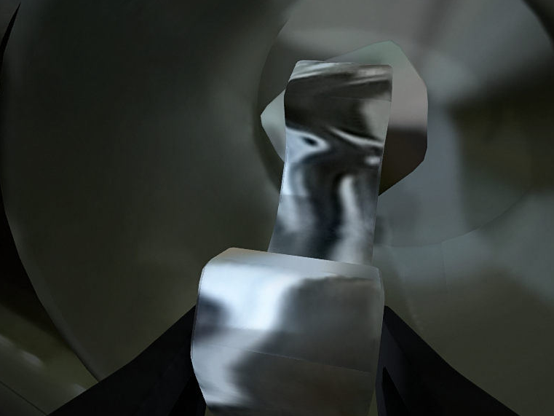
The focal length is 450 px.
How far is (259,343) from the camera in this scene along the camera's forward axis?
0.089 m

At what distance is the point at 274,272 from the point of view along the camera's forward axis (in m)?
0.092

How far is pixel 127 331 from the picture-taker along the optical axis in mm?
180

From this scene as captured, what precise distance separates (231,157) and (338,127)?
112 millimetres

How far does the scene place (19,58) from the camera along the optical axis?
107 mm

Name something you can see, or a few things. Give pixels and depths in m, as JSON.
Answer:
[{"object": "grey brake shoe", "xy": [289, 304], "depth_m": 0.089}]

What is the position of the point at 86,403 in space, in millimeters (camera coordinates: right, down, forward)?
(-28, 29, 67)

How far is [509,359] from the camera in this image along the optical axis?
20.1cm

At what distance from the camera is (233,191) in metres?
0.265

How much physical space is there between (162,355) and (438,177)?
235mm

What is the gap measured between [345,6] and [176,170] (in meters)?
0.130

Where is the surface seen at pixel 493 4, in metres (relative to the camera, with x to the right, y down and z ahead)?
(0.108, -0.102, 0.225)

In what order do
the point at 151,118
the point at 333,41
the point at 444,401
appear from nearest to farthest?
the point at 444,401 < the point at 151,118 < the point at 333,41

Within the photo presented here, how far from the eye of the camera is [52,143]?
13.5 centimetres

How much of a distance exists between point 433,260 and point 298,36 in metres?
0.162

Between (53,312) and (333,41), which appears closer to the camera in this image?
(53,312)

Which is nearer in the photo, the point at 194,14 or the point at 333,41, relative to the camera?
the point at 194,14

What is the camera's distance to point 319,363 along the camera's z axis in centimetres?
8.7
